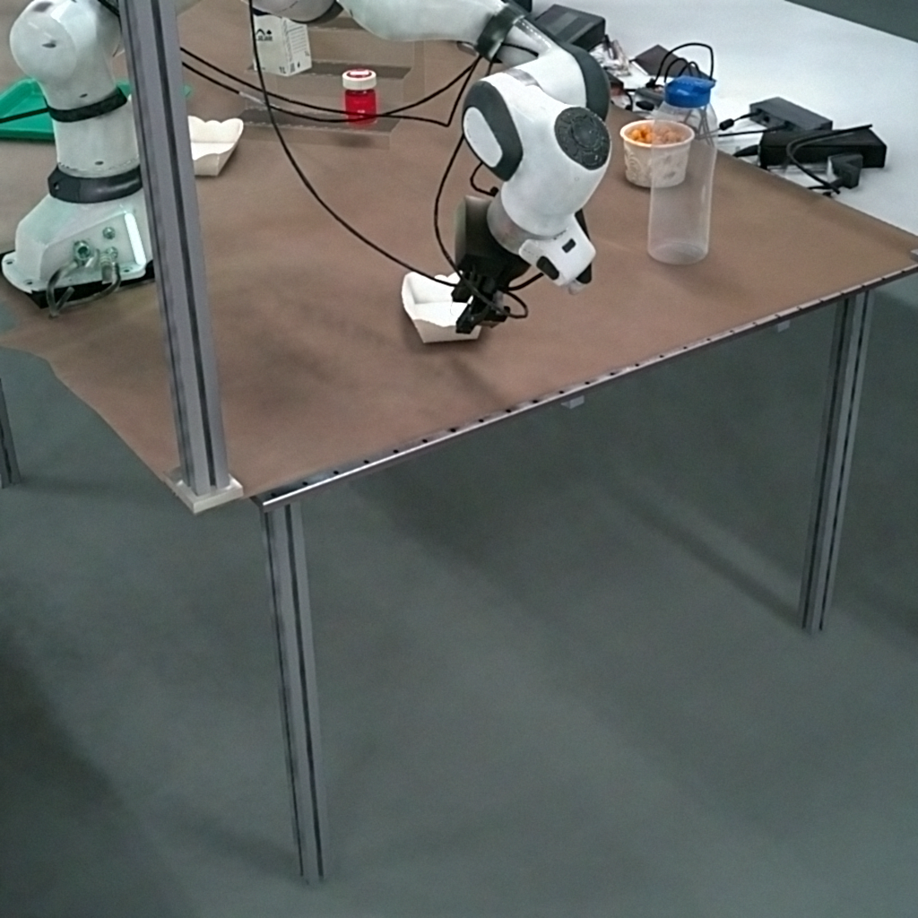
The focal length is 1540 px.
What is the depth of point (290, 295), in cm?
213.3
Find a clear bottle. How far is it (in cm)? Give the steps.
Pixel: (680, 169)
Opposite edges: (679, 264), (685, 108)
Apparent size = √((685 − 679)² + (264 − 108)²) = 156 px
Real size ≈ 22.3 cm
Distance from the camera = focal length × real size / apparent size = 1540 × 22.3 / 156 = 220.1 cm
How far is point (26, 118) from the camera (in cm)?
274.2
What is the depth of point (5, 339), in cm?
203.5
